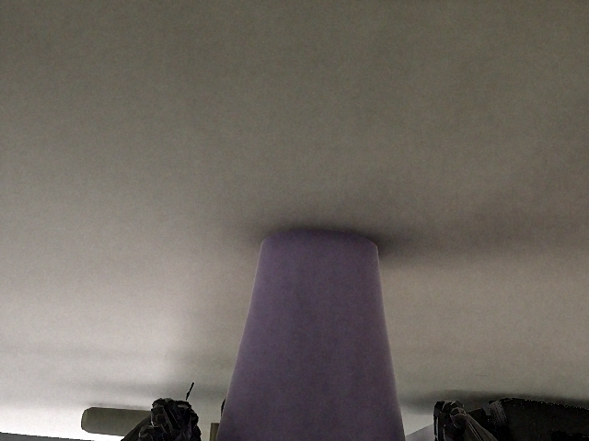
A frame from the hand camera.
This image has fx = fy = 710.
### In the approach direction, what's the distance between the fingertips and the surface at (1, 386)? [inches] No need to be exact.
7 in

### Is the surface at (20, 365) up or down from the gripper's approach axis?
Down

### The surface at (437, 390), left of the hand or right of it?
Right

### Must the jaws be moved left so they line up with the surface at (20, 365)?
Yes

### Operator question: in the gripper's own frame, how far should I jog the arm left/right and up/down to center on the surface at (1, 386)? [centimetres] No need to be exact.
15 cm left; 15 cm down

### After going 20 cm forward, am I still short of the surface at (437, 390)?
No

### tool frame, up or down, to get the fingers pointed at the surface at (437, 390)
Down

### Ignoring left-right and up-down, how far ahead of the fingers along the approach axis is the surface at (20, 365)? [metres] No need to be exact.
0.13 m

